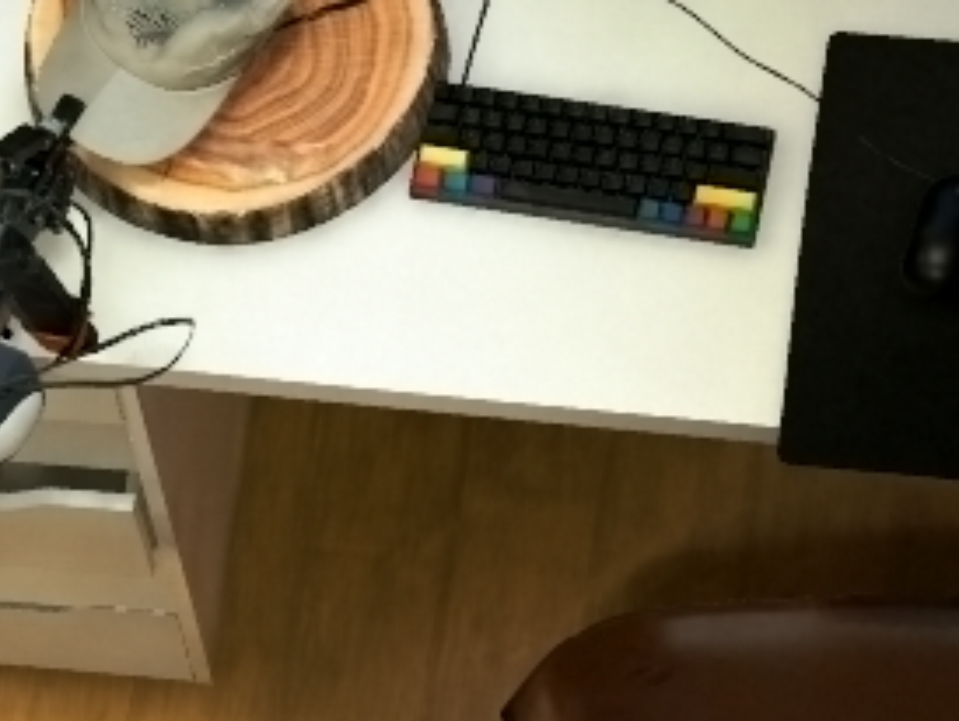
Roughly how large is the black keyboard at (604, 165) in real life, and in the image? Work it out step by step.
True size ≈ 28.8 cm
Edges: (420, 139), (766, 188)
Size in pixels = √((766 − 420)² + (188 − 139)²) = 349 px
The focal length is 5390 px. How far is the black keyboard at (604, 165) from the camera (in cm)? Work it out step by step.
Distance = focal length × true size / size in pixels = 5390 × 28.8 / 349 = 444.8 cm
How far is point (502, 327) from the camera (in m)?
4.439
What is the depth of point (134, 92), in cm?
441.9
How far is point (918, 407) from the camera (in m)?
4.353
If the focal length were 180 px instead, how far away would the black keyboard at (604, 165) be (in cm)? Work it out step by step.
Distance = focal length × true size / size in pixels = 180 × 28.8 / 349 = 14.9 cm
